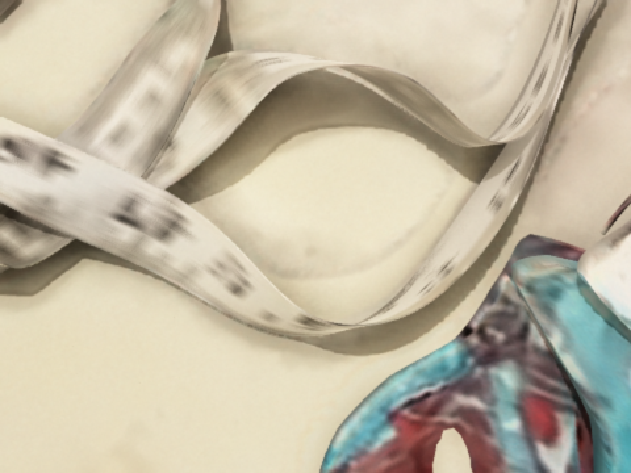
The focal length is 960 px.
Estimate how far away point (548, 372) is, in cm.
21.2
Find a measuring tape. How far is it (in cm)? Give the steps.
Location: (108, 195)
Endpoints: (301, 54), (301, 336)
Apparent span = 336 - 54 = 282 px
Real span ≈ 6.0 cm
Distance from the camera = focal length · real span / apparent span = 960 · 6.0 / 282 = 20.4 cm
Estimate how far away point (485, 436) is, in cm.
21.7
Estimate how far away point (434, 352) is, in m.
0.218
